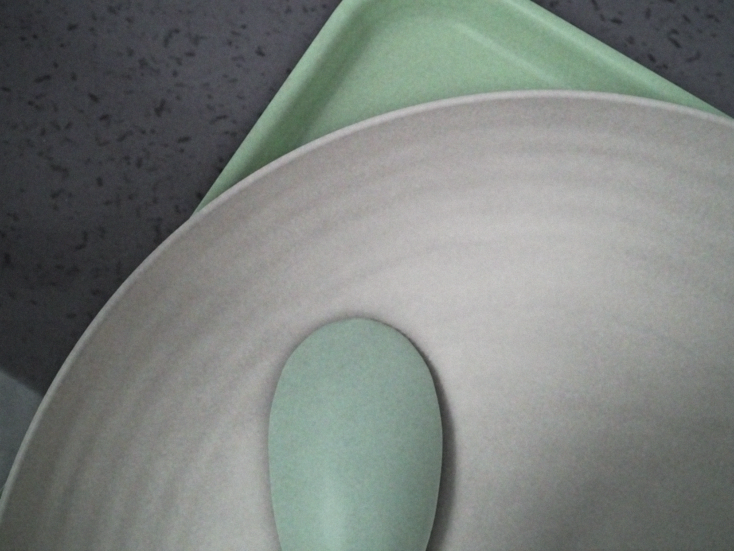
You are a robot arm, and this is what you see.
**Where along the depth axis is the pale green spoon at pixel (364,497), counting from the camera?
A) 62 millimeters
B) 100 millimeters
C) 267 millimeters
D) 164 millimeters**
D) 164 millimeters

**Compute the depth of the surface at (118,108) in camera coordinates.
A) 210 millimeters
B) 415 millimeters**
A) 210 millimeters

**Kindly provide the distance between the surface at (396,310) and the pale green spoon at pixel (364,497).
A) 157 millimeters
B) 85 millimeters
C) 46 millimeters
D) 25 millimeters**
C) 46 millimeters

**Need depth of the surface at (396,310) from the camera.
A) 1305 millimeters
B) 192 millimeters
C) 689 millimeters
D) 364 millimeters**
B) 192 millimeters

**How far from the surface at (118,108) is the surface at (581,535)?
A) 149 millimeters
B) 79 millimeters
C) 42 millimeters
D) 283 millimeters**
A) 149 millimeters

